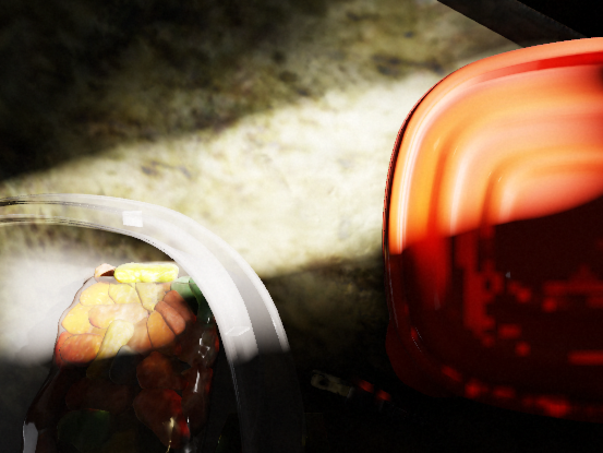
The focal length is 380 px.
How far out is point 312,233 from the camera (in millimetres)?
190

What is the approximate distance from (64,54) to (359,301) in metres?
0.219

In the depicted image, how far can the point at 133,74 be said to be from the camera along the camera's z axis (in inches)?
8.39

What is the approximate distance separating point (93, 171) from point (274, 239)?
11.5 cm

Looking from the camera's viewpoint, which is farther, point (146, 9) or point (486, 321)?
point (146, 9)

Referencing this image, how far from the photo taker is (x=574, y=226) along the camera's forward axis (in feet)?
0.552

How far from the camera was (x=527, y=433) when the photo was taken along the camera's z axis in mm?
167

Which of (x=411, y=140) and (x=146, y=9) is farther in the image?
(x=146, y=9)

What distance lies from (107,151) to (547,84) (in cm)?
22.3

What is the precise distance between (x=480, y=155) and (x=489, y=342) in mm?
84

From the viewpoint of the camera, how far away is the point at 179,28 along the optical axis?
20.9cm

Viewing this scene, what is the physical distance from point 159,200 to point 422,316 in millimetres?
150

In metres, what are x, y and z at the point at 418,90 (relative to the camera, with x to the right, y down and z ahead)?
(0.054, -0.063, 0.184)

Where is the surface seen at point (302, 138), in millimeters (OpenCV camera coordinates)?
(0, -44, 194)

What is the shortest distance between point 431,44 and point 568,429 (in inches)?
7.28

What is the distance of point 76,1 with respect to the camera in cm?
22.2

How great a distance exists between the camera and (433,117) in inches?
7.09

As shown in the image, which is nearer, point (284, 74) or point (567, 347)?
point (567, 347)

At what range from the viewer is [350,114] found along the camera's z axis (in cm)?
19.0

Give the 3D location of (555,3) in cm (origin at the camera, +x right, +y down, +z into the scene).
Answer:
(29.9, -26.1, 48.0)

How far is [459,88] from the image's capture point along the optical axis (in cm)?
17.5
